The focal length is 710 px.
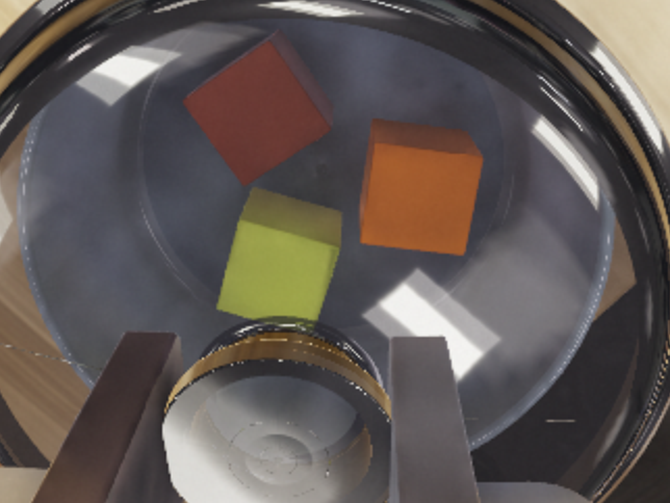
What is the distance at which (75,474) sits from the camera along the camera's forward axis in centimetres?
6.3

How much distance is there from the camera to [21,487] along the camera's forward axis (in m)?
0.065

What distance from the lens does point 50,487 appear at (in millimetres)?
61

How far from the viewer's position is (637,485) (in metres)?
1.195

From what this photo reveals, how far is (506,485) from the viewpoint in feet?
0.216

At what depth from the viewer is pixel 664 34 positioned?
0.178 m
